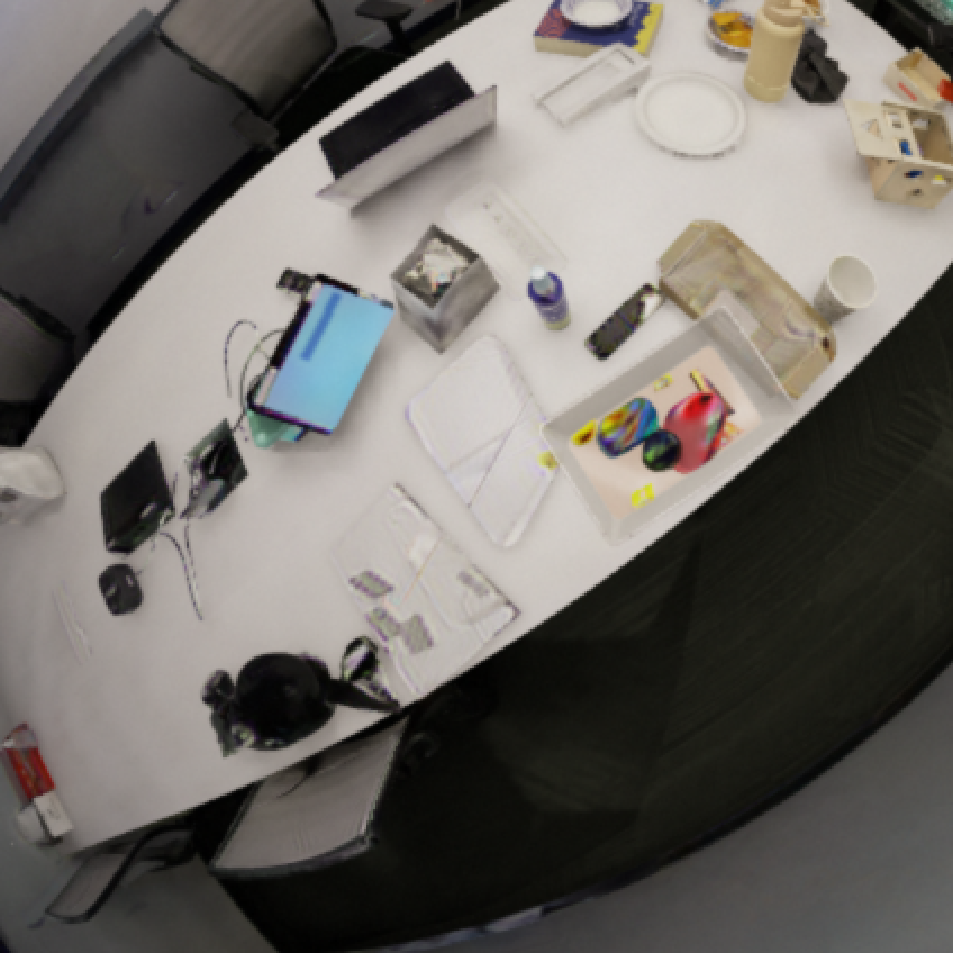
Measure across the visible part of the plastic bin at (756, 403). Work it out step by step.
True size ~ 20.0 cm
Opposite edges: (627, 364), (709, 485)
Size in pixels = sqrt((709 - 627)**2 + (485 - 364)**2) = 146 px
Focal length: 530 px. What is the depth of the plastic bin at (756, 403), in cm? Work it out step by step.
Distance from the camera = focal length * true size / size in pixels = 530 * 20.0 / 146 = 72.6 cm
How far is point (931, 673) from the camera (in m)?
1.16
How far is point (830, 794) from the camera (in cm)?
105.3
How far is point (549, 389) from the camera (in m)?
0.86
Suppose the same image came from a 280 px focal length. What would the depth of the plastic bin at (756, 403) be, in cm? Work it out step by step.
Distance from the camera = focal length * true size / size in pixels = 280 * 20.0 / 146 = 38.4 cm
